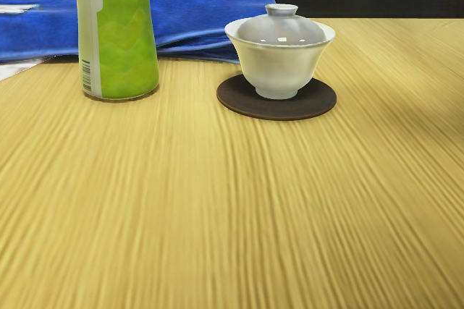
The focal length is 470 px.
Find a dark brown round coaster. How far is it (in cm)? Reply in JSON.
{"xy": [232, 97], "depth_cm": 38.3}
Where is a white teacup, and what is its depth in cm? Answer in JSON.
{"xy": [269, 65], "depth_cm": 35.4}
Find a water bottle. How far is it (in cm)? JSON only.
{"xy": [102, 19], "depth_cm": 35.0}
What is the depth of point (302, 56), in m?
0.349
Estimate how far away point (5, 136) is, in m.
0.320
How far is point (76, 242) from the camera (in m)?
0.226
